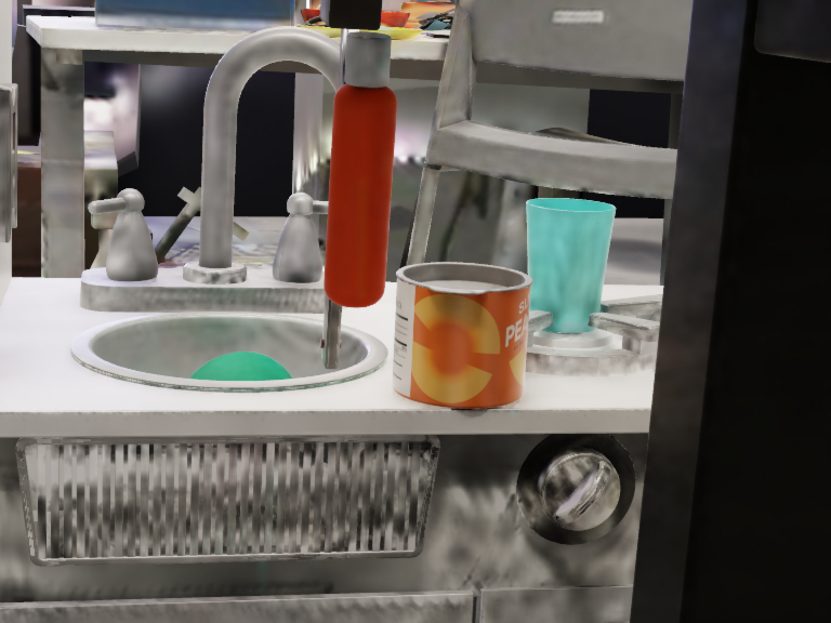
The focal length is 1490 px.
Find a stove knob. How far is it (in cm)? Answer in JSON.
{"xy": [571, 500], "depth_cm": 71.2}
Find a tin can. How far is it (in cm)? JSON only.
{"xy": [442, 353], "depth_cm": 69.2}
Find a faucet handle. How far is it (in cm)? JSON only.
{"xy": [294, 238], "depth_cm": 89.1}
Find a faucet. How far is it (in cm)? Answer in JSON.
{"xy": [220, 110], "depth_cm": 86.7}
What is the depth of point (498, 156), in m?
1.946
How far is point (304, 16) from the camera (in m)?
2.232
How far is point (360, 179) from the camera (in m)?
0.480
